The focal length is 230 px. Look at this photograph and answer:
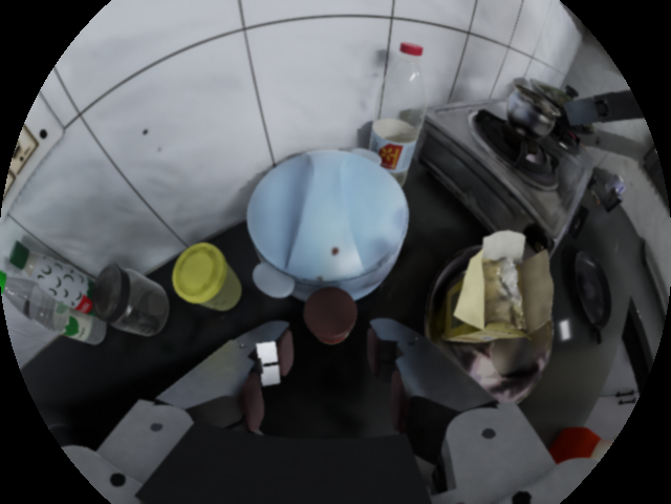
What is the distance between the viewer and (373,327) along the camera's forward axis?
16.5cm

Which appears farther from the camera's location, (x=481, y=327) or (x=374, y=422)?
(x=374, y=422)

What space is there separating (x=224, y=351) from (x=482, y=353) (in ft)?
1.149

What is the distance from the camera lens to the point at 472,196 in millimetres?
322

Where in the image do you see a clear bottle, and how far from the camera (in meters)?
(395, 113), 0.269 meters

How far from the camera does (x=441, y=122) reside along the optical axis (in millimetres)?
319

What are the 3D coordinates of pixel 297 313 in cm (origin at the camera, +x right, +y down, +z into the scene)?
(-5.5, 8.8, 32.2)

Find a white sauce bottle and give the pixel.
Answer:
(81,290)

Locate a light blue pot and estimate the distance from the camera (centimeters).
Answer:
(277,288), 23.6 centimeters

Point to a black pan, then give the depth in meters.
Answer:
[586, 275], 0.329 meters

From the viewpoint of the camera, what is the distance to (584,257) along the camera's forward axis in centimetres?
34.6

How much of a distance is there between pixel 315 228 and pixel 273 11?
0.249m

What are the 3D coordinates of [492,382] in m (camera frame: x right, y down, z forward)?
(0.242, 0.201, 0.261)

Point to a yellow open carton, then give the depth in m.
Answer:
(536, 296), 0.182 m

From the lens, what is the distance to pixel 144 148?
0.191 meters

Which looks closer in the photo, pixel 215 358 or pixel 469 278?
pixel 215 358

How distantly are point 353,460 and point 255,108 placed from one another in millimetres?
321

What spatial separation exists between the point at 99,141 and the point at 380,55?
0.384 m

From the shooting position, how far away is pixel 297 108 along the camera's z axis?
0.274m

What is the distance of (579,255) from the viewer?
1.130 ft

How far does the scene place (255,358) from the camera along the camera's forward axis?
12.3 centimetres

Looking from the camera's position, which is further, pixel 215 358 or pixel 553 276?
pixel 553 276

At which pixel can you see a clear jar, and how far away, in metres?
[136,317], 0.238 metres
